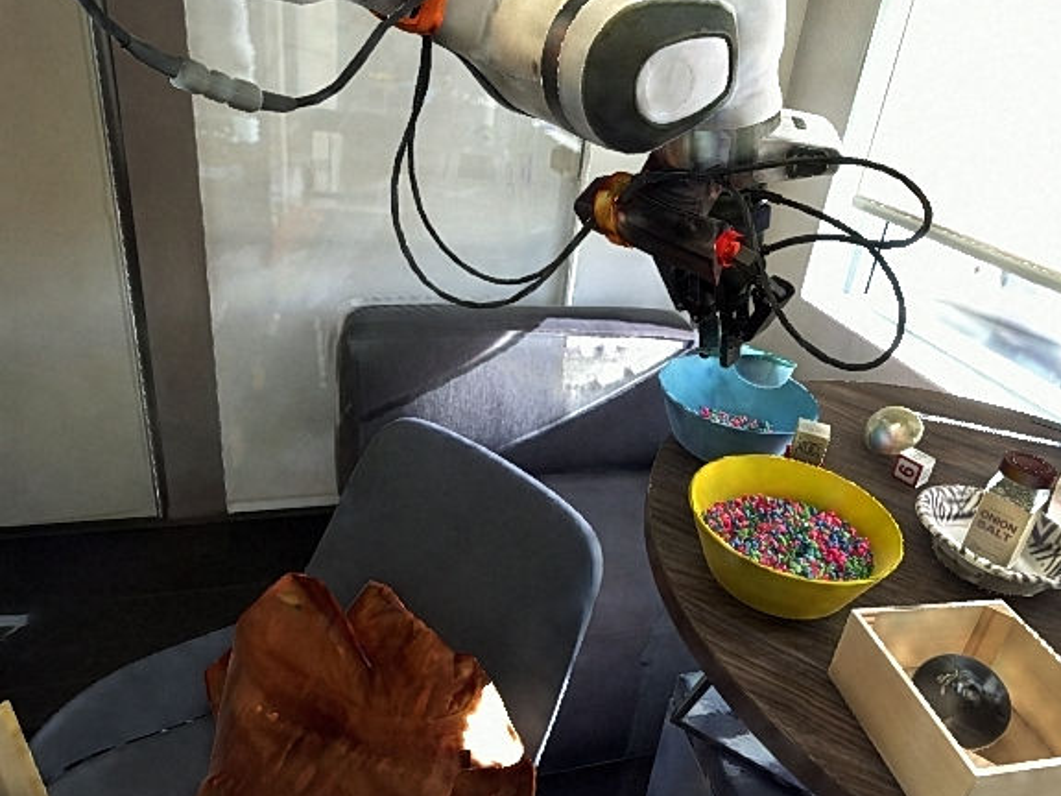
Operator: Can you estimate how wide the yellow bowl at x=851, y=503 actually is? Tell me briefly.
Robot: 16.2 centimeters, roughly.
